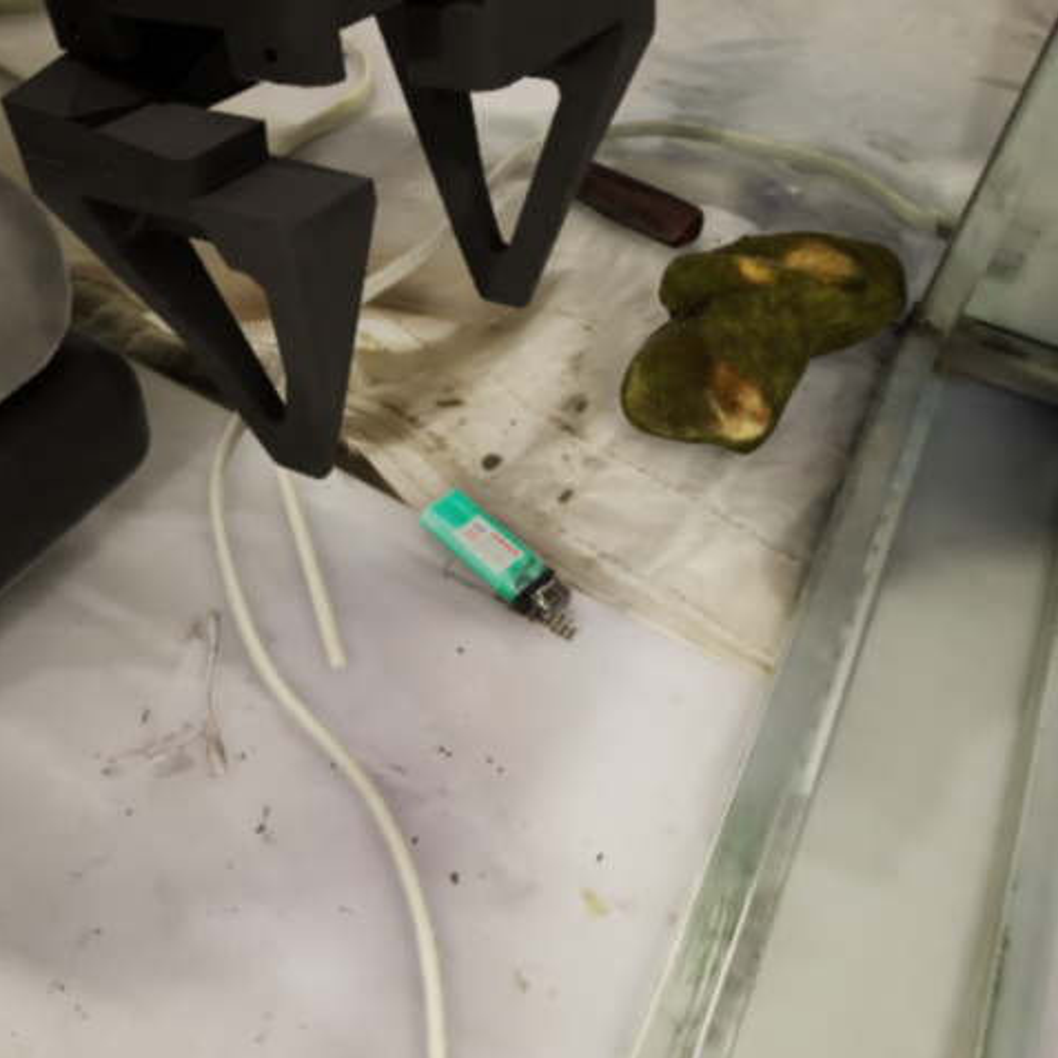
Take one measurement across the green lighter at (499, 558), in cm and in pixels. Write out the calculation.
Physical size ~ 8.1 cm
Opposite edges: (435, 502), (559, 611)
Size in the image = sqrt((559 - 435)**2 + (611 - 502)**2) = 165 px
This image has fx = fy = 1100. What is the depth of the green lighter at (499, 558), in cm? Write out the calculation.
Depth = focal length * physical size / size in the image = 1100 * 8.1 / 165 = 54.0 cm
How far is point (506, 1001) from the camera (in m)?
0.394
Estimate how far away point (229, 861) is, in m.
0.417
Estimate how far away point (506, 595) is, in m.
0.496
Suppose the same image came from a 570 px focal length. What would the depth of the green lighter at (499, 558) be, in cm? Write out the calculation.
Depth = focal length * physical size / size in the image = 570 * 8.1 / 165 = 28.0 cm
